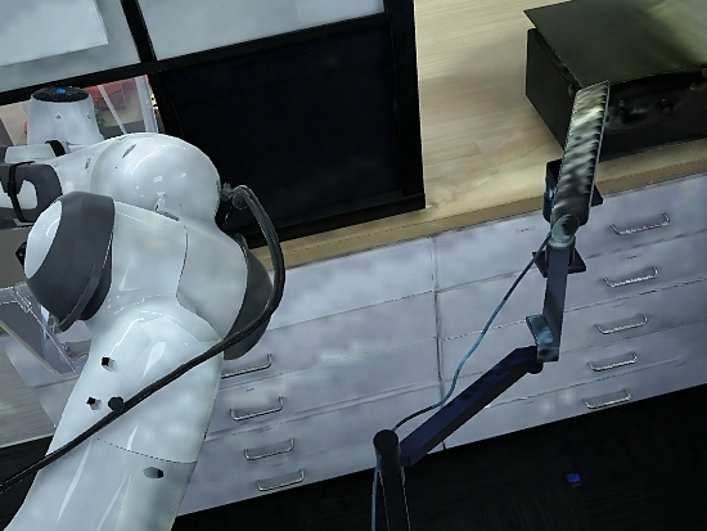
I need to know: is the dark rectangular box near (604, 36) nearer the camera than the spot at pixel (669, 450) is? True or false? true
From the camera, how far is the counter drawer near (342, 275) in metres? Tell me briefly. Depth: 1.56 m.
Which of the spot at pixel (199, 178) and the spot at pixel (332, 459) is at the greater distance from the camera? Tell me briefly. The spot at pixel (332, 459) is more distant.
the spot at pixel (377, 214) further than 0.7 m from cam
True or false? true
